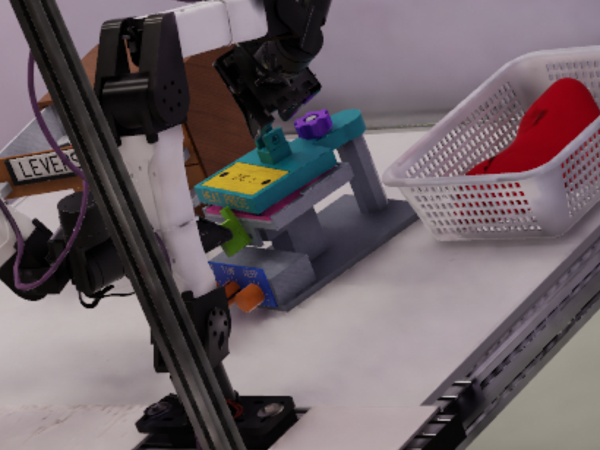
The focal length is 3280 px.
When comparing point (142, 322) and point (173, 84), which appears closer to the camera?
point (173, 84)

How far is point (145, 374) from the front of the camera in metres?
3.992

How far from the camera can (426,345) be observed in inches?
148.76

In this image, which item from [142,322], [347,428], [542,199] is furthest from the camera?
[142,322]

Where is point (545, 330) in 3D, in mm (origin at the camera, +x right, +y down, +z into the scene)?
(282, 122, 3786)

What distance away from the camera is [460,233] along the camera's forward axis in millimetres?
3999

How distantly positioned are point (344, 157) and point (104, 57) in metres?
0.543

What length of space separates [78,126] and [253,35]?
2.214 ft

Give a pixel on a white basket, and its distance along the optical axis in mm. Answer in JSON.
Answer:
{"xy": [555, 206], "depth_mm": 3893}

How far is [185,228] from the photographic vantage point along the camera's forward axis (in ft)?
12.135

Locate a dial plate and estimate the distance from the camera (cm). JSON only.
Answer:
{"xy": [249, 278], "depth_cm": 402.6}

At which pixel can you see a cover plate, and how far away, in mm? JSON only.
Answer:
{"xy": [246, 178], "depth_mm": 4071}

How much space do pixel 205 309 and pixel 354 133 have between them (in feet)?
1.663

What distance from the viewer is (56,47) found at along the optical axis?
3139mm

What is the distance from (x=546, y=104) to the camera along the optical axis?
4116 mm

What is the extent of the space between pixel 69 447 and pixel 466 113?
68.1cm

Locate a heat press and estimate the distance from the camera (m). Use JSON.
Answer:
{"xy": [331, 244], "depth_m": 4.128}

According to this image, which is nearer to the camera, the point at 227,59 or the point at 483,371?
the point at 483,371

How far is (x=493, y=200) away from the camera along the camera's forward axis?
12.869 feet

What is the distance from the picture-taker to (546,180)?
12.697ft

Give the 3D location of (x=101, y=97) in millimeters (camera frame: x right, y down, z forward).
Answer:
(-223, -144, 3688)
